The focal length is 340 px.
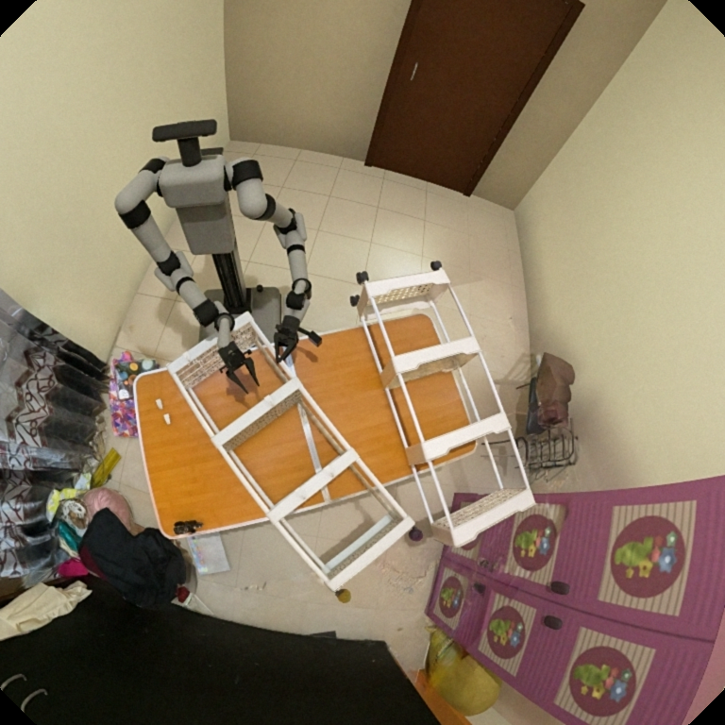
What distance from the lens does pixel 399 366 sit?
3.436 feet

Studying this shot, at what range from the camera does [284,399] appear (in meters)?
0.971

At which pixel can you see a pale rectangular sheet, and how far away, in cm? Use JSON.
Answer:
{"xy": [210, 561], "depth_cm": 149.0}

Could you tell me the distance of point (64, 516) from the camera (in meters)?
1.210

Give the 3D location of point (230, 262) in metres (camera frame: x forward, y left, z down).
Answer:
(1.352, 0.577, -0.436)

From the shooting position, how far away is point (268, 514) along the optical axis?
83.0 centimetres

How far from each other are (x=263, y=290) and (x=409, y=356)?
3.825ft

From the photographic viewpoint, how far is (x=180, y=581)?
49.02 inches

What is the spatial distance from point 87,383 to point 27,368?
0.536m

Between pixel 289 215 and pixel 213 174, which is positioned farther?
pixel 289 215

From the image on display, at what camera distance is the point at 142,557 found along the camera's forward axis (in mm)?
1214

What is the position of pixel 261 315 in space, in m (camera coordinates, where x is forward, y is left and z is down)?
(1.827, 0.567, -0.264)

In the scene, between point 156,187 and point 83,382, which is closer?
point 156,187

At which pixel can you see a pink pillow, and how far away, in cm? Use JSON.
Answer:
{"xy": [114, 501], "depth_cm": 129.4}

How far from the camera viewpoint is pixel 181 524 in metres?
0.899

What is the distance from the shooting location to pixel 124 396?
157.8 cm

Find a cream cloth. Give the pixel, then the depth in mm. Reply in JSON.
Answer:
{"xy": [70, 594], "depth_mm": 848}

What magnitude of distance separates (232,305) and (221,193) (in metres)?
0.966

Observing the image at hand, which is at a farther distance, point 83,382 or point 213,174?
point 83,382

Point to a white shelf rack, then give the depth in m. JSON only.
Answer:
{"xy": [461, 529], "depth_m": 0.907}

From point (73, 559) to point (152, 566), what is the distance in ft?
2.002
